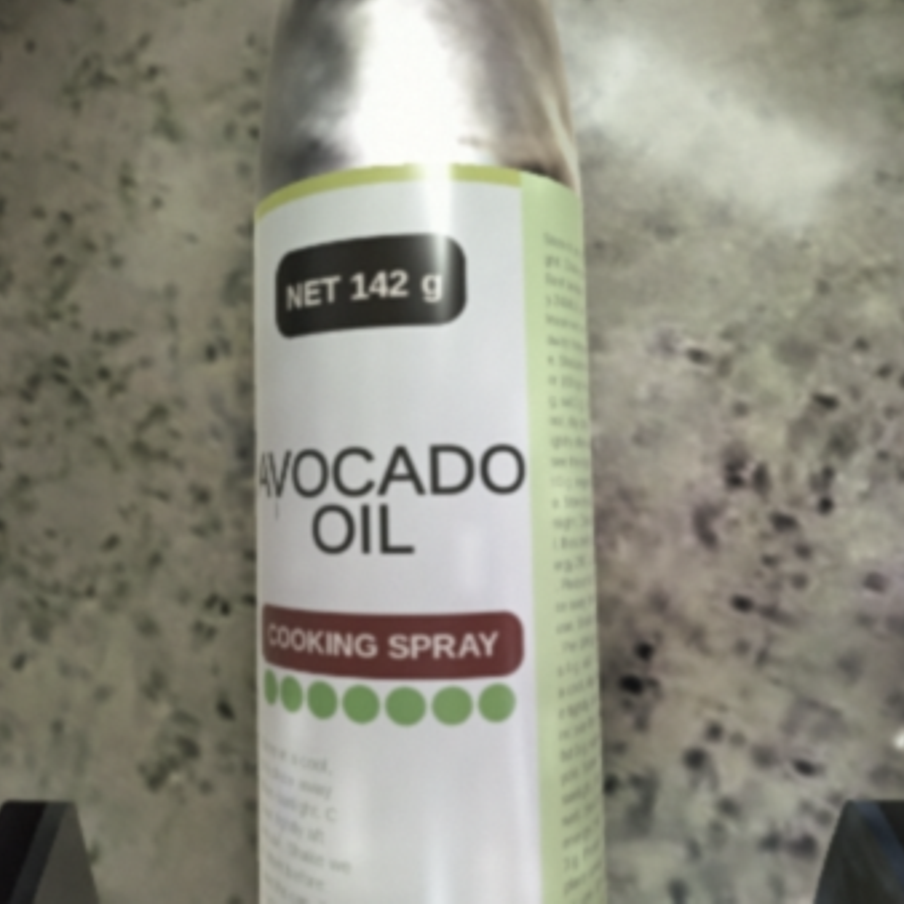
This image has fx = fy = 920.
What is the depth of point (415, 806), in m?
0.116
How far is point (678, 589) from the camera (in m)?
0.162
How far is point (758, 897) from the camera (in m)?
0.157
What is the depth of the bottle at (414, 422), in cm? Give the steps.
Actual size ≈ 4.8 cm
Endpoints: (257, 425), (590, 420)
Size in pixels = √((590 - 257)² + (425 - 420)²) = 333 px
Distance from the camera = focal length × actual size / size in pixels = 920 × 4.8 / 333 = 13.3 cm
